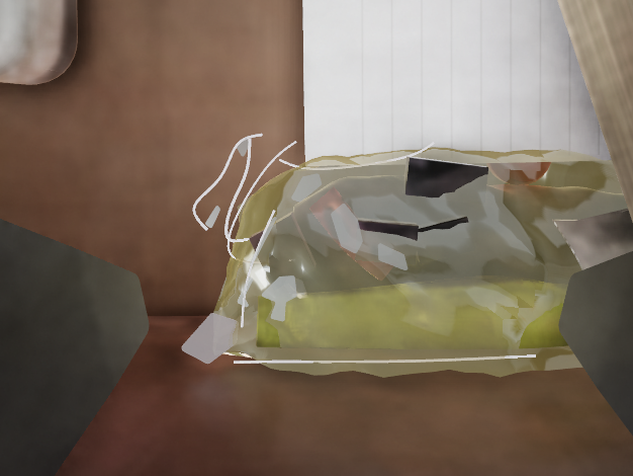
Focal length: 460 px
Measure how far point column 295, row 72 and point column 574, row 111 are from each other. (Unit: inches) Leave out the unit.
2.9
Now find how far point column 222, row 13 is from point column 427, row 10. (Unit: inches) Leave out the unit.
2.2
Tell me the distance from the camera to point column 222, row 13. (Unit: inches) Leave out the unit.
4.9
Ranking point column 427, row 10 and point column 222, row 182 by distance from the camera, which comes out farther?
point column 222, row 182
How far into the scene is point column 209, row 111, counting from the camera in inches? Leave out the unit.
5.1
Estimate how far from the lens point column 574, row 111 is. (Unit: inches) Leave out the unit.
4.3
